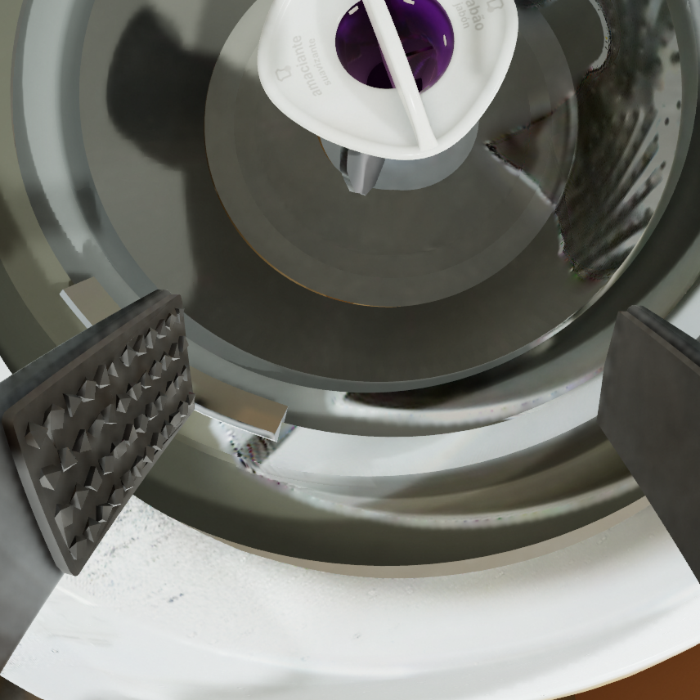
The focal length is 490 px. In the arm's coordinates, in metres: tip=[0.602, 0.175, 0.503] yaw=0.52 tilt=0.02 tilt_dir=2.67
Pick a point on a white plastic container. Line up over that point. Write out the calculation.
White plastic container: at (426, 54)
Going straight down, the gripper lands at: (406, 200)
Offset right in the picture ≈ 0.009 m
Offset up in the picture ≈ 0.111 m
Picture right, in the arm's axes = (cos(yaw), sin(yaw)) = (cos(0.52), sin(0.52)) = (0.868, 0.497)
Picture up, in the arm's axes = (-sin(yaw), cos(yaw)) = (-0.497, 0.868)
Move = offset right · picture right + offset up · picture up = 0.009 · (0.868, 0.497) + 0.111 · (-0.497, 0.868) = (-0.047, 0.101) m
New position = tip + move = (0.602, 0.175) + (-0.047, 0.101) = (0.555, 0.276) m
Length of the move = √((-0.047)² + 0.101²) = 0.111 m
Lined up already (within 0.02 m)? 0.111 ≥ 0.02, so no
